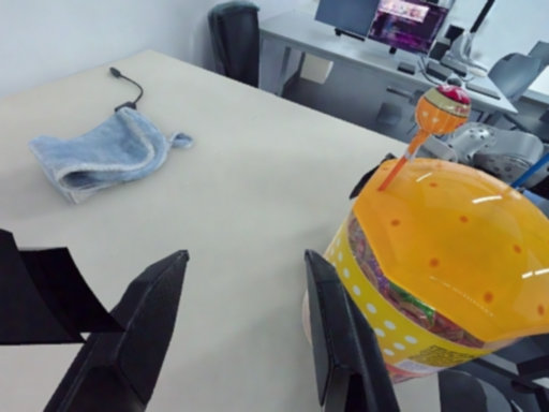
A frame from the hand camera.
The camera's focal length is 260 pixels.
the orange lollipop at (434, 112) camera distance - 5.4 inches
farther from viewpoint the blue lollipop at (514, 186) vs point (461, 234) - the blue lollipop at (514, 186)
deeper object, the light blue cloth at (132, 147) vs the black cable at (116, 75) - the black cable
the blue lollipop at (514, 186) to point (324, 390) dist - 8.2 inches
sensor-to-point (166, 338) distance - 3.7 inches
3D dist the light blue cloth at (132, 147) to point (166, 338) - 16.7 inches
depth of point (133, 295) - 3.1 inches
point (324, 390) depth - 2.8 inches
